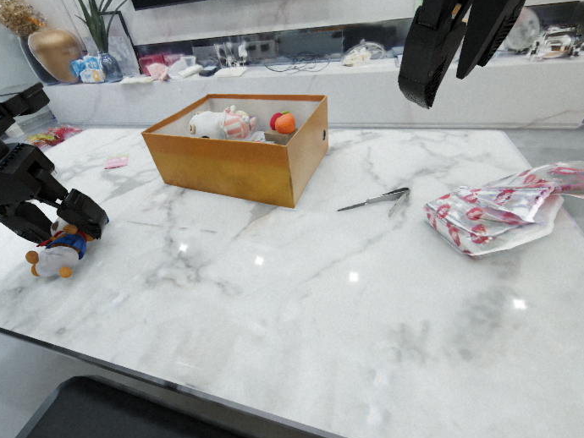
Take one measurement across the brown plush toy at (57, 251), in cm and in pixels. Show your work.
True span: about 5.9 cm
Endpoints: (42, 241), (76, 265)
Span in pixels = sqrt((76 - 42)^2 + (265 - 241)^2) = 42 px
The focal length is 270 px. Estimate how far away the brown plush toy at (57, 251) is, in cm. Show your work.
Distance from the camera = focal length * true span / span in pixels = 270 * 5.9 / 42 = 37.9 cm
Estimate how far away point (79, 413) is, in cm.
37.1
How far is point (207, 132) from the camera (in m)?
0.495
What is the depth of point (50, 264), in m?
0.369
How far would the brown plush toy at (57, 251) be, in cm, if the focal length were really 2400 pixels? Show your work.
Distance from the camera = focal length * true span / span in pixels = 2400 * 5.9 / 42 = 337.1 cm
